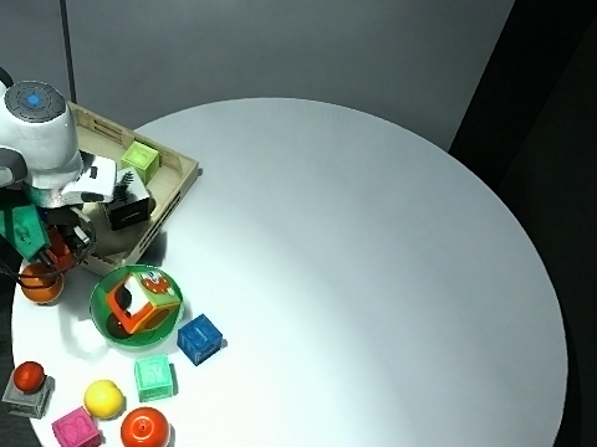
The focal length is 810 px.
Query: Please identify which of point 133,54 and the pink block at 77,431 is nearest the camera. Return JSON.
Result: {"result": "pink block at 77,431"}
Query: How far back from the lens is the green block at 153,369, in feet? Return JSON.
Result: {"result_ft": 4}
Query: Give the depth of the yellow fruit at 105,400 relative to the camera. Report lengths in feet. Return JSON.
Result: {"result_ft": 4}
Query: In this image, is the blue block at 195,344 over 7.9 ft away from the camera? Return JSON.
Result: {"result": false}
Query: Given point 327,293 and point 573,130, return the one farther from the camera. Return JSON.
Result: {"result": "point 573,130"}
Query: Estimate the camera's range to point 593,132. Report lengths in feet. Return JSON.
Result: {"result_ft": 6}
Query: Along the viewing direction, how far away is point 581,32, in feet? Return JSON.
Result: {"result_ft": 6}
